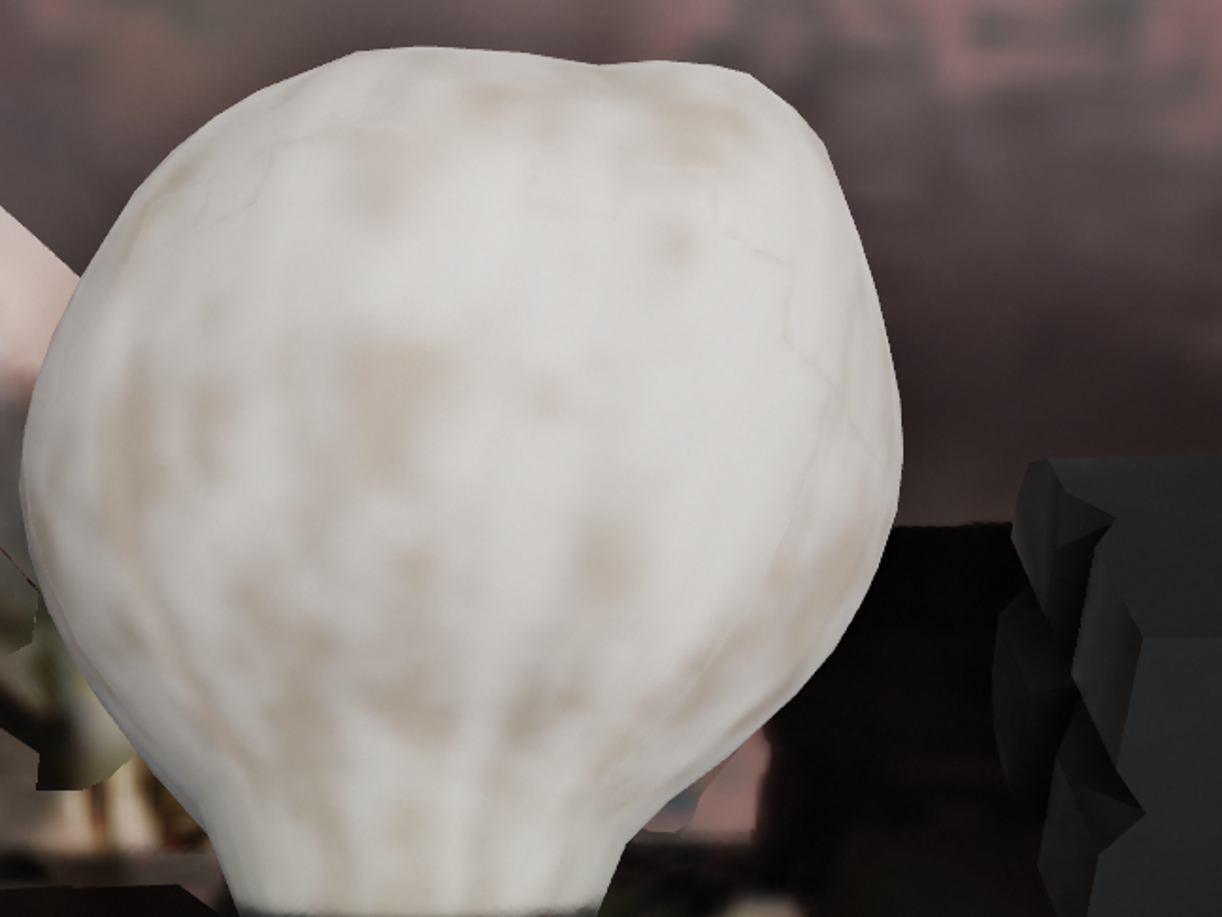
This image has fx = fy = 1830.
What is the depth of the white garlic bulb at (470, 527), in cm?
8.7
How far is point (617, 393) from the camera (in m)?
0.075
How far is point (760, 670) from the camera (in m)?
0.084
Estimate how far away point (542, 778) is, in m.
0.084
